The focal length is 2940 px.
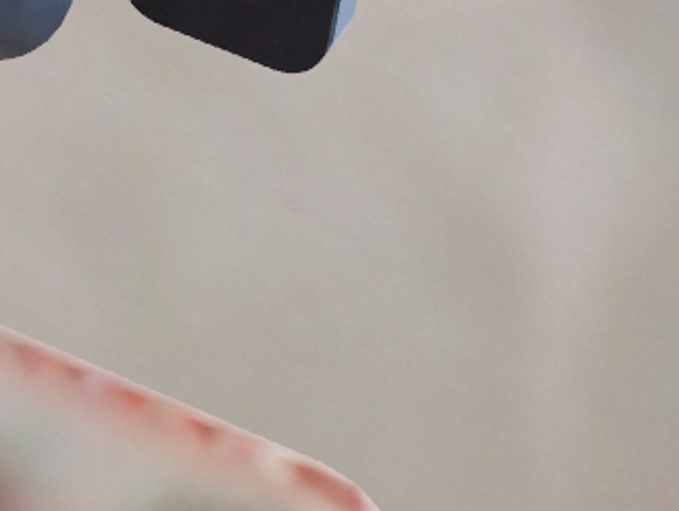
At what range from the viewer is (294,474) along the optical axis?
27.6cm

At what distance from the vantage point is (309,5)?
27.4cm

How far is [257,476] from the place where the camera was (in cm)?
27.5

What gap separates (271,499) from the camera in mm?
272

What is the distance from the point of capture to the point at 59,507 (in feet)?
0.879
